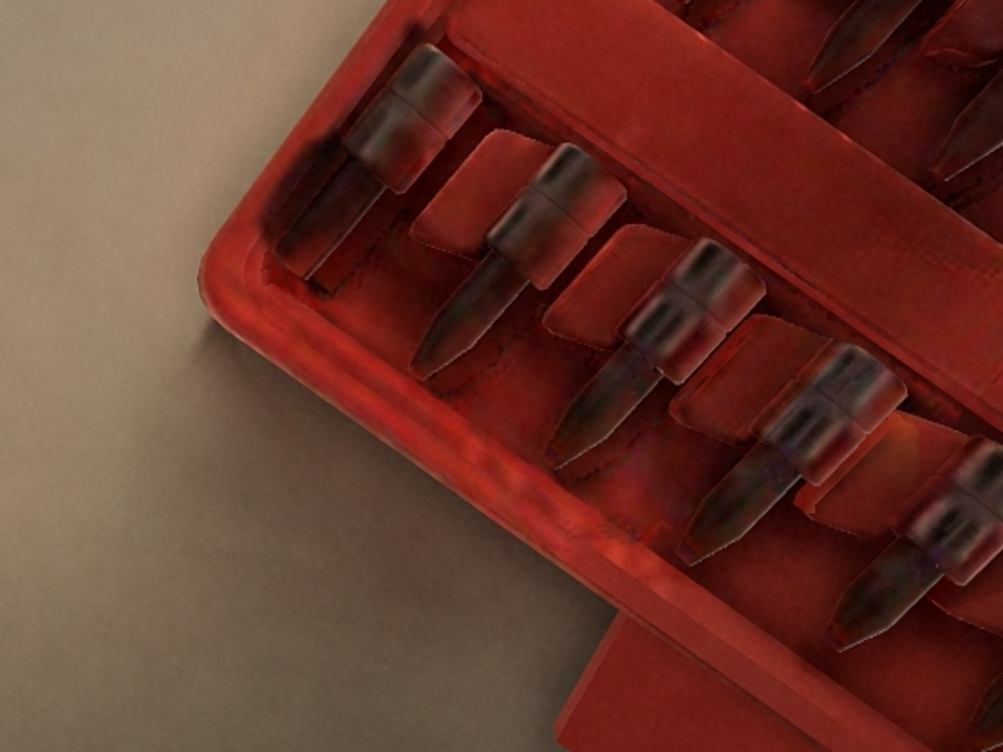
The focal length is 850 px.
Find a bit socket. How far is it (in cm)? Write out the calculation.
Pixel: (835, 422)
Edge pixels: (681, 559), (876, 359)
Span in the image = √((876 − 681)² + (559 − 359)²) = 279 px
Real span ≈ 3.8 cm
Distance = focal length × real span / span in the image = 850 × 3.8 / 279 = 11.6 cm
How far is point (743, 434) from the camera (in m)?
0.123
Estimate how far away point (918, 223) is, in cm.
11.7
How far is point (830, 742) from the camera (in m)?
0.119
